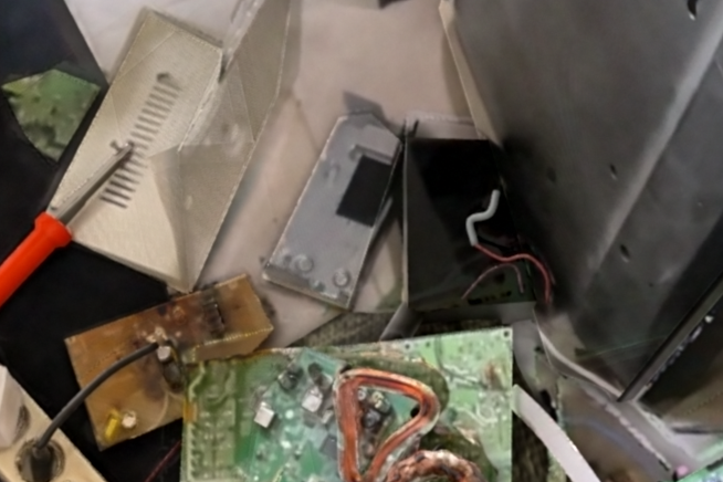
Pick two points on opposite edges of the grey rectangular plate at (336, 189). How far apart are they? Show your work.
Physical span ~ 7.1 cm
Opposite edges: (304, 191), (376, 218)
Span in the image = sqrt((376 - 304)**2 + (218 - 191)**2) = 77 px
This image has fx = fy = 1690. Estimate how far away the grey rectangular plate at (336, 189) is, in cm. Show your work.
Distance from the camera = focal length * physical span / span in the image = 1690 * 7.1 / 77 = 155.8 cm
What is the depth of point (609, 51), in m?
1.189
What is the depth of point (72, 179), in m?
1.527
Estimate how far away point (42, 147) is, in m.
1.542
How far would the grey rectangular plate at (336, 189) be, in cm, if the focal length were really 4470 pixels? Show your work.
Distance from the camera = focal length * physical span / span in the image = 4470 * 7.1 / 77 = 412.2 cm
